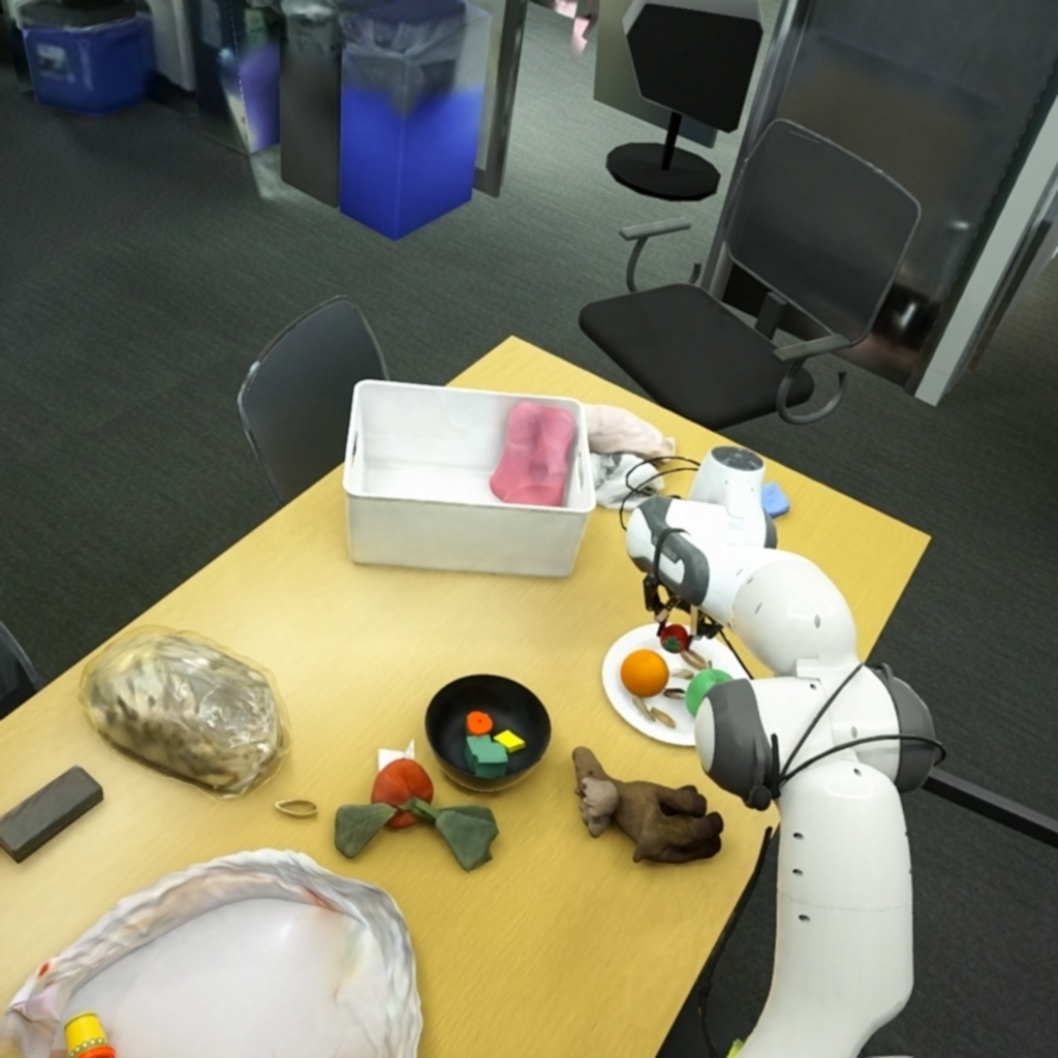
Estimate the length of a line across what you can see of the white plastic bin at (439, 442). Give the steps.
Actual size ≈ 39.5 cm
Opposite edges: (345, 470), (594, 492)
Size in the image = sqrt((594 - 345)^2 + (492 - 470)^2) = 250 px
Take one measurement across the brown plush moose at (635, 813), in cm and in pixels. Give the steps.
Actual size ≈ 20.3 cm
Opposite edges: (574, 792), (722, 843)
Size in the image = sqrt((722 - 574)^2 + (843 - 792)^2) = 157 px
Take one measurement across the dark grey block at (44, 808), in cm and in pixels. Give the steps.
Actual size ≈ 5.7 cm
Opposite edges: (33, 793), (62, 830)
Size in the image = sqrt((62 - 33)^2 + (830 - 793)^2) = 47 px
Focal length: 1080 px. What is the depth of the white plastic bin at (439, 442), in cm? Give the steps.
Depth = focal length * actual size / size in the image = 1080 * 39.5 / 250 = 170.6 cm
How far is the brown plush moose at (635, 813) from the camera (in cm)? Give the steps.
Depth = focal length * actual size / size in the image = 1080 * 20.3 / 157 = 139.6 cm
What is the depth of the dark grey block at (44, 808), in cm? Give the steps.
Depth = focal length * actual size / size in the image = 1080 * 5.7 / 47 = 131.0 cm
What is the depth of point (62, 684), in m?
1.474
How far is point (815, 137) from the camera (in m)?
2.857
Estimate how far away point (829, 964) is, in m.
0.868
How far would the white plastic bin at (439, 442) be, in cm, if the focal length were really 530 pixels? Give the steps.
Depth = focal length * actual size / size in the image = 530 * 39.5 / 250 = 83.7 cm
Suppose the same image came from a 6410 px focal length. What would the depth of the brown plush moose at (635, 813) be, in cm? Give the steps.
Depth = focal length * actual size / size in the image = 6410 * 20.3 / 157 = 828.8 cm
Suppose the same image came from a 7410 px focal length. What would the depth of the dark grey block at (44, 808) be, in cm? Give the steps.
Depth = focal length * actual size / size in the image = 7410 * 5.7 / 47 = 898.7 cm
